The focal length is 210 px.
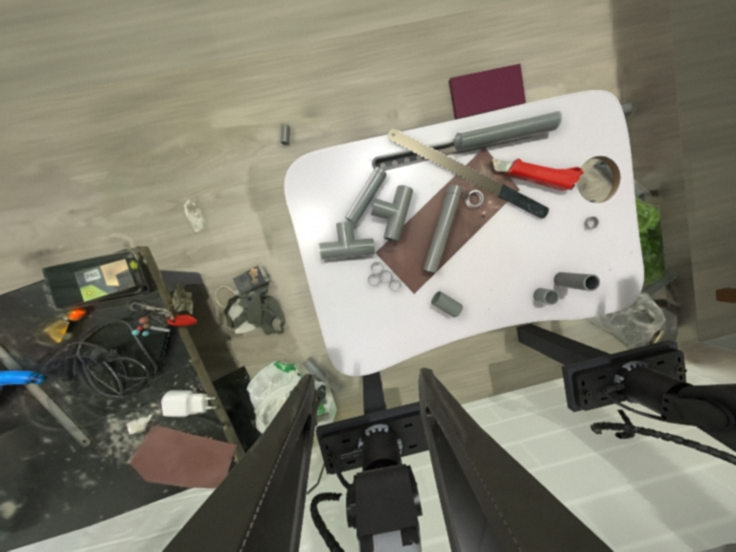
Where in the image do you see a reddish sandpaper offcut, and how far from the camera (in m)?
[203,470], 0.394 m

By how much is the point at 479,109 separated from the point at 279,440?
2.503 ft

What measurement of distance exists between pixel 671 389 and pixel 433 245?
41.3 cm

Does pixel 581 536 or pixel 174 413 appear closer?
pixel 581 536

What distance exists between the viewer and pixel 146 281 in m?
0.339

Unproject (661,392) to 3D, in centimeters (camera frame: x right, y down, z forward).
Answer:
(44.5, 17.6, 32.5)

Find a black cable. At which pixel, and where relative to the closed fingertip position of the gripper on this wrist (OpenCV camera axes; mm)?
[103, 352], offset (-427, 76, 251)

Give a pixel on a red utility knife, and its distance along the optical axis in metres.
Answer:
(563, 177), 0.341 metres

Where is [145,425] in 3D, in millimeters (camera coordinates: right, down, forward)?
(-396, 266, 381)

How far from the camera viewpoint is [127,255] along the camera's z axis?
1.155 ft

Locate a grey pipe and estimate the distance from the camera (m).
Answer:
[367,195], 0.325 m

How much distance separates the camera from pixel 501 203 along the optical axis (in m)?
0.355

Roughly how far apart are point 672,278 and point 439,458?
98.2cm

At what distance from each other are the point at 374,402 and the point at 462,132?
1.666ft

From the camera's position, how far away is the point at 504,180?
35.2 cm

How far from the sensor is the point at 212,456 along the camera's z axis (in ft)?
1.284

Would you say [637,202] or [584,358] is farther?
[637,202]

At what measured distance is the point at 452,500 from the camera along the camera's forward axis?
0.071 metres

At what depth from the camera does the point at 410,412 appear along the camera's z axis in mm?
378

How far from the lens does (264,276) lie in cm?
56.8
